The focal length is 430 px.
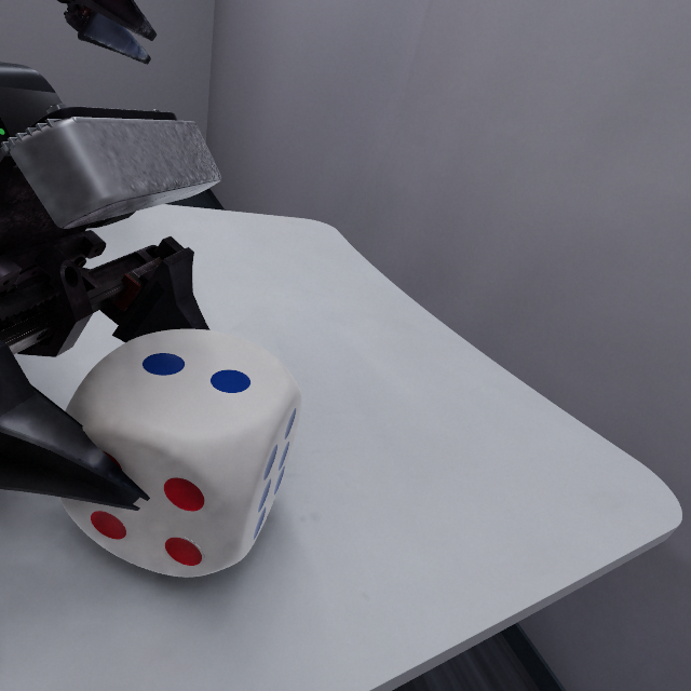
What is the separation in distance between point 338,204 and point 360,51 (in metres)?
0.458

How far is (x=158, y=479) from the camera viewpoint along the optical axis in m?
0.156

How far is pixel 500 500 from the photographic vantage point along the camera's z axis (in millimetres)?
295

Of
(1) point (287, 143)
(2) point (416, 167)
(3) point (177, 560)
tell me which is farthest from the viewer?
(1) point (287, 143)

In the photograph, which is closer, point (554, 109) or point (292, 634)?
point (292, 634)

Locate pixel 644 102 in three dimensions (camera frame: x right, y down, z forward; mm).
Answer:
(440, -359, 634)

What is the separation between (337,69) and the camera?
1470mm

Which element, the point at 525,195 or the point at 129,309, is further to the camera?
the point at 525,195

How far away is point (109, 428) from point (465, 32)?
1.120 metres

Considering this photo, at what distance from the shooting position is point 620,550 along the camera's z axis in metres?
0.281

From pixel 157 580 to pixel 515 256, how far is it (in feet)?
2.696

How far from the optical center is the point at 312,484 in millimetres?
271

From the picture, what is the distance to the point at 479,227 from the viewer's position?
3.035ft

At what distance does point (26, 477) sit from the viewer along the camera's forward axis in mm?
159

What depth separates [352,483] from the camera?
0.914 ft

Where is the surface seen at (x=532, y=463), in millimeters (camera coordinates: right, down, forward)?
(147, 93, 338)

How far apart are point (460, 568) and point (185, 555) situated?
0.152 meters
